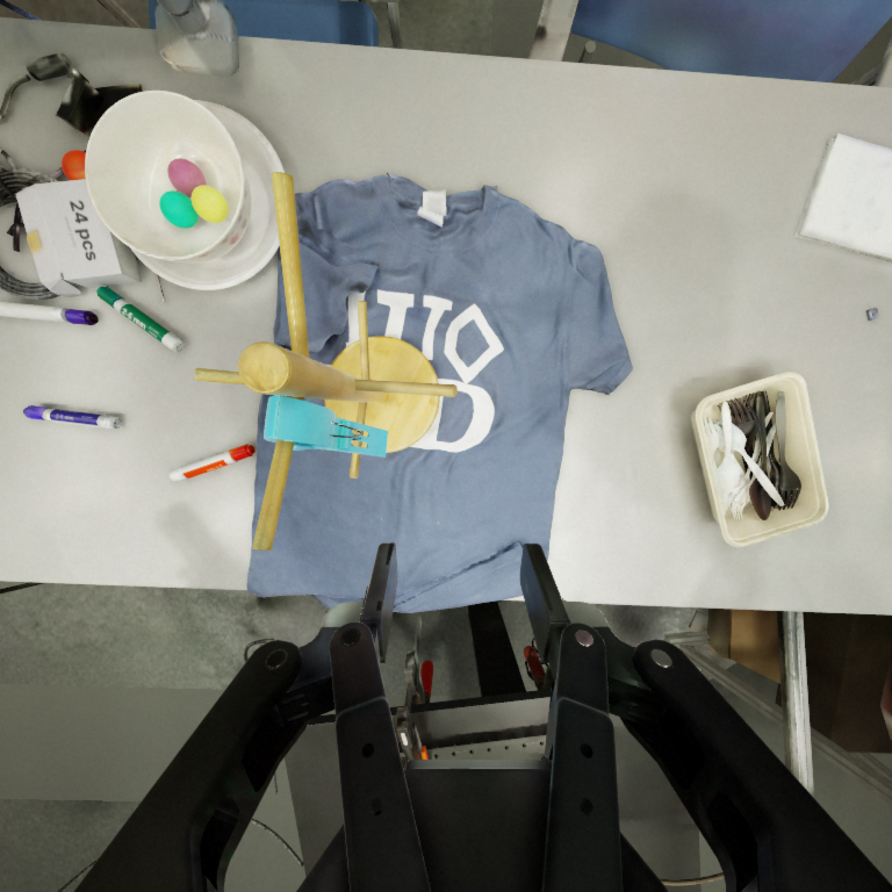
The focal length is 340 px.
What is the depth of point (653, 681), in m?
0.09
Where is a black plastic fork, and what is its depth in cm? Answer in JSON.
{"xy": [790, 484], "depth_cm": 49.0}
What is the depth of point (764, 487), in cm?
49.6
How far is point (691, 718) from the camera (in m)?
0.08
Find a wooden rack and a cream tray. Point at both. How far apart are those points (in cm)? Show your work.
Wooden rack: at (364, 378), depth: about 36.4 cm
Cream tray: at (806, 446), depth: about 47.8 cm
Gap across the image: about 59.2 cm
Depth gap = 47.8 - 36.4 = 11.4 cm
Distance = sqrt(gap across the image^2 + depth gap^2) = sqrt(59.2^2 + 11.4^2) = 60.3 cm
